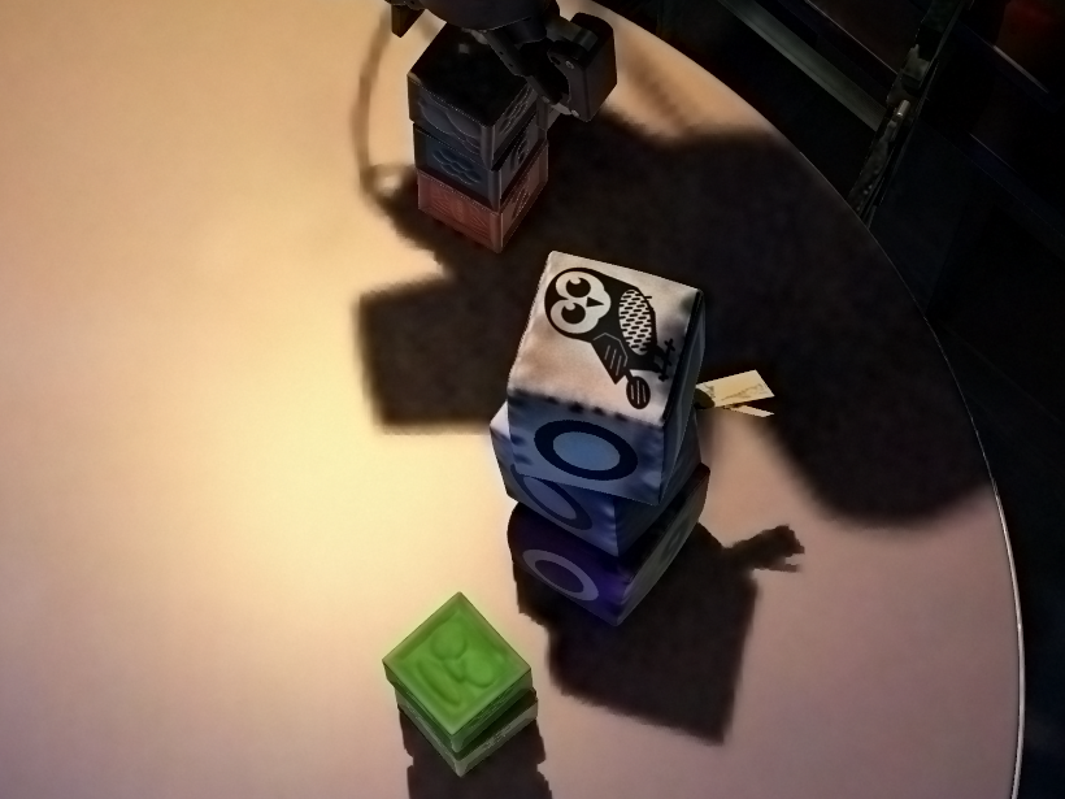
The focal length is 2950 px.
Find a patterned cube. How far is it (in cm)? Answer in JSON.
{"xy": [630, 399], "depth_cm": 142.1}
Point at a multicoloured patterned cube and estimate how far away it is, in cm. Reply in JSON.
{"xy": [535, 543], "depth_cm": 158.9}
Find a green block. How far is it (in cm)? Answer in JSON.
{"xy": [456, 661], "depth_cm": 146.5}
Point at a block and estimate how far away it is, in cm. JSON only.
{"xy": [456, 761], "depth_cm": 151.2}
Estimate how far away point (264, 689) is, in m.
1.625
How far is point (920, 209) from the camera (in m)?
2.488
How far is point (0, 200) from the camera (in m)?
1.699
